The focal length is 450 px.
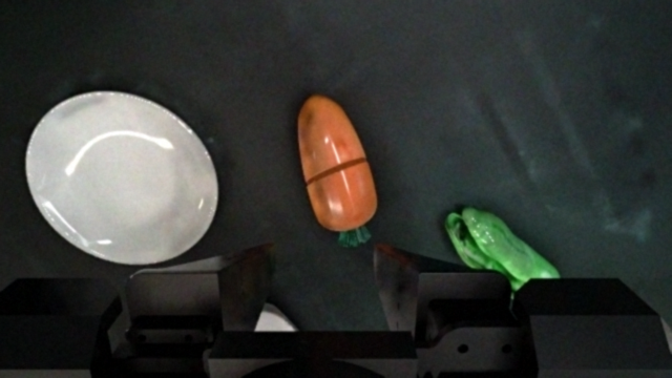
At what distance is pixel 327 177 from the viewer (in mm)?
221

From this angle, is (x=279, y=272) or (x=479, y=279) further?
(x=279, y=272)

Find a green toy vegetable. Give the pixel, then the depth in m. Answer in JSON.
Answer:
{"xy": [508, 249], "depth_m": 0.258}

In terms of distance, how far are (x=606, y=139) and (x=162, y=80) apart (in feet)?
0.799

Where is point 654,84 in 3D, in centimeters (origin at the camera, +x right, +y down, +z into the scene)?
(17.1, -5.6, 24.3)

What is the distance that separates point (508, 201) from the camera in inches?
10.50

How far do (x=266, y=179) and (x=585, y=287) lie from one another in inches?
6.78

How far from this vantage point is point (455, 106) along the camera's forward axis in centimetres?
24.4

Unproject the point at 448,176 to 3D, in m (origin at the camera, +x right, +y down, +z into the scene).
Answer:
(0.065, -0.007, 0.259)

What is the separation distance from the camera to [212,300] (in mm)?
140

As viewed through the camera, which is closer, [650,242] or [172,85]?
[172,85]

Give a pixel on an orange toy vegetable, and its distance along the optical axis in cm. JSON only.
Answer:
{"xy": [341, 186], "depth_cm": 22.2}

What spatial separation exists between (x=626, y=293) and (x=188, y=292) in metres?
0.126

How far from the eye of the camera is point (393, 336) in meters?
0.111

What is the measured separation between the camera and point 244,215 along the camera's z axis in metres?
0.264

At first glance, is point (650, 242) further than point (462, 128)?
Yes

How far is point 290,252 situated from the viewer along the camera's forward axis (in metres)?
0.275

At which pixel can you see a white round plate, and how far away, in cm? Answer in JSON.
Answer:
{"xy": [105, 203], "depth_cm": 25.6}

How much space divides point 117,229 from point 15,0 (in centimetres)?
12.5

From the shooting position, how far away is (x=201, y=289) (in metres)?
0.138
